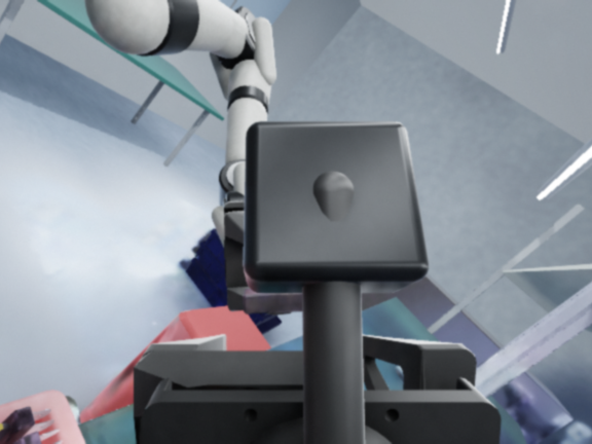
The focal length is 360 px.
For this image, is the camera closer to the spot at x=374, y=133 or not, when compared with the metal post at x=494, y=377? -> yep
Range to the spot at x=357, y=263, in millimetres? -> 79
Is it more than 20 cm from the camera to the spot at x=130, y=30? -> yep
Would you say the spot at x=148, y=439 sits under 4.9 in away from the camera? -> yep
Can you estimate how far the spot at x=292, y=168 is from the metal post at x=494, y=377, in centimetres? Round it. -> 78
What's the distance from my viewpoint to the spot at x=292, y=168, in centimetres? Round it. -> 9
